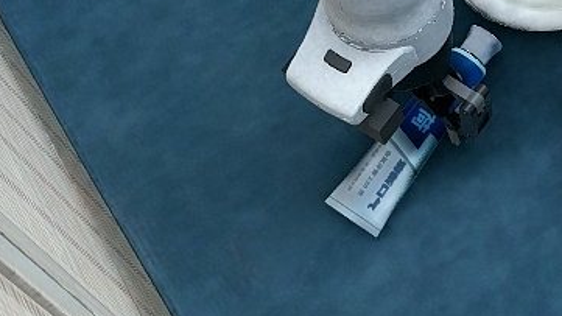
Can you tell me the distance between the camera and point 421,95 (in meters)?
1.380

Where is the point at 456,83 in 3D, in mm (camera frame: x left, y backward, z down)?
(-131, -1361, -56)

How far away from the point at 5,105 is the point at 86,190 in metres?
0.188

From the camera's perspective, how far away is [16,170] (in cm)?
133.5

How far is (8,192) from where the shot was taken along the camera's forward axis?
1258 millimetres

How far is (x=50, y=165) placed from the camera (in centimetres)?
150.9

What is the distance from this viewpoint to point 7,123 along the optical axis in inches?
55.74

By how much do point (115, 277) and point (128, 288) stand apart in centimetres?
3.4

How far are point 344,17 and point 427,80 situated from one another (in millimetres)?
117

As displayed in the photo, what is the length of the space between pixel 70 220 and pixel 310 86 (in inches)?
10.41

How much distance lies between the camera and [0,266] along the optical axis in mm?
1080

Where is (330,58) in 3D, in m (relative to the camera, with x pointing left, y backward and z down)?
(-0.035, -1.283, -0.070)

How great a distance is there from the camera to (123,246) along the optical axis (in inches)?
65.08

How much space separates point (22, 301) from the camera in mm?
1103

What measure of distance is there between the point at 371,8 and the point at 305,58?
9.4 centimetres

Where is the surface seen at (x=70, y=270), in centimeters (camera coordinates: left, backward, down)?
(15.2, -132.0, 8.1)

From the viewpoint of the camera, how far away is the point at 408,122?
4.823ft
